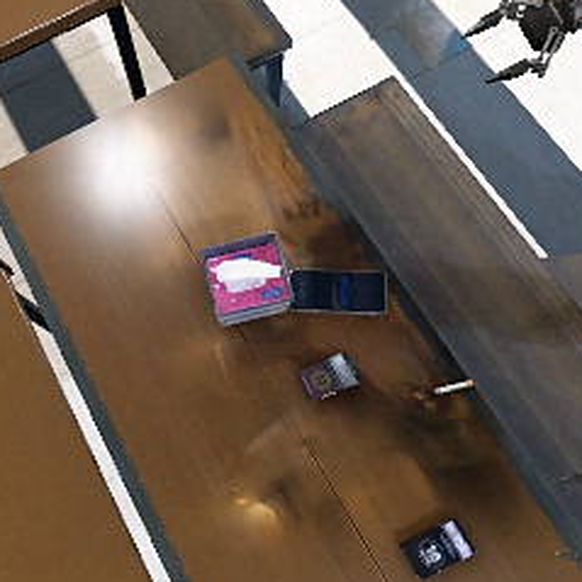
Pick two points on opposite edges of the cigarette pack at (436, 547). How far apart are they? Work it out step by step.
True span ≈ 9.9 cm
Opposite edges: (409, 563), (464, 533)
Apparent span = √((464 − 409)² + (563 − 533)²) = 63 px
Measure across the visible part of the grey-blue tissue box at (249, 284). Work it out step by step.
True span ≈ 13.8 cm
Opposite edges: (238, 240), (258, 317)
Apparent span = √((258 − 238)² + (317 − 240)²) = 80 px
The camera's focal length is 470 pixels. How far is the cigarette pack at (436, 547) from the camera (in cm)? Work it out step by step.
Distance = focal length × true span / apparent span = 470 × 9.9 / 63 = 73.9 cm
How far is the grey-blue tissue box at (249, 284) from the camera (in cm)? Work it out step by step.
Distance = focal length × true span / apparent span = 470 × 13.8 / 80 = 81.1 cm
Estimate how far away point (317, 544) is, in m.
0.77
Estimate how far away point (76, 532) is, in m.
1.08
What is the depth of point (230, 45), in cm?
139.3
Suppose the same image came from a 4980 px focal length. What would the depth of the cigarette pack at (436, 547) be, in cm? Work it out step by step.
Distance = focal length × true span / apparent span = 4980 × 9.9 / 63 = 782.6 cm
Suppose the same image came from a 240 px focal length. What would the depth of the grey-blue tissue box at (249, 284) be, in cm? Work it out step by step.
Distance = focal length × true span / apparent span = 240 × 13.8 / 80 = 41.4 cm
